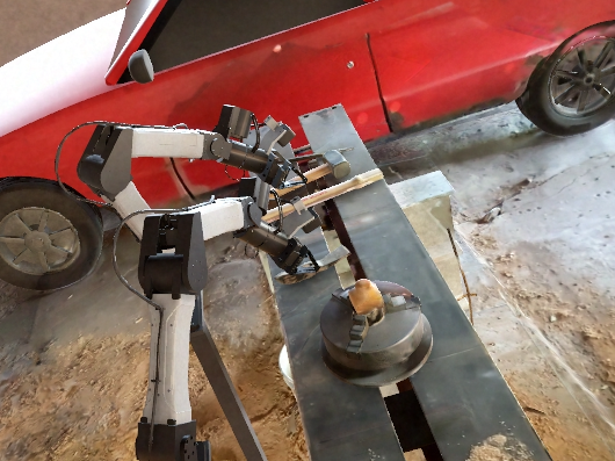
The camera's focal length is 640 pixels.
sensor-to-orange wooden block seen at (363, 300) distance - 1.09 m.
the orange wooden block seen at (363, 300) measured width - 0.05 m.
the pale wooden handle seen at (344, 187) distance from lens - 1.62 m.
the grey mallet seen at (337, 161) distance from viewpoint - 1.69 m.
